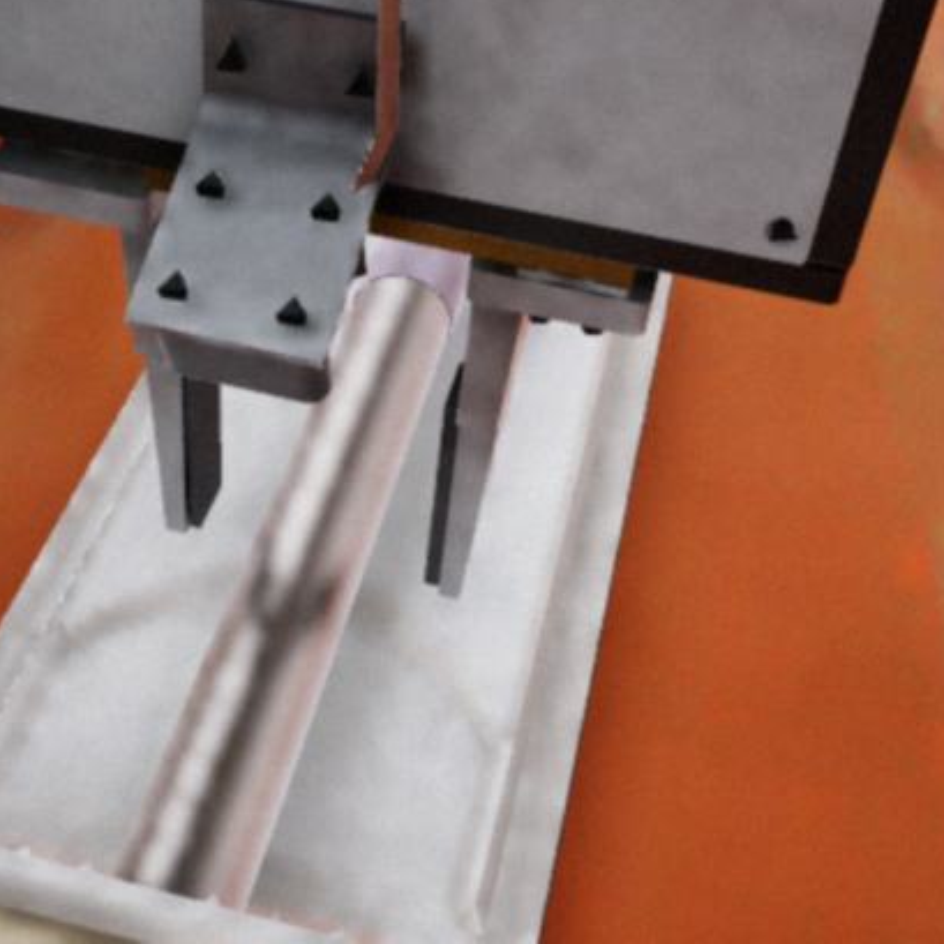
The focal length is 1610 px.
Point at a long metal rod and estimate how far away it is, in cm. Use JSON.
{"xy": [255, 682], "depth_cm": 27.6}
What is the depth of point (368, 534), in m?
0.311
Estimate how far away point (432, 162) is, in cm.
22.0
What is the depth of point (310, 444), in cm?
32.0
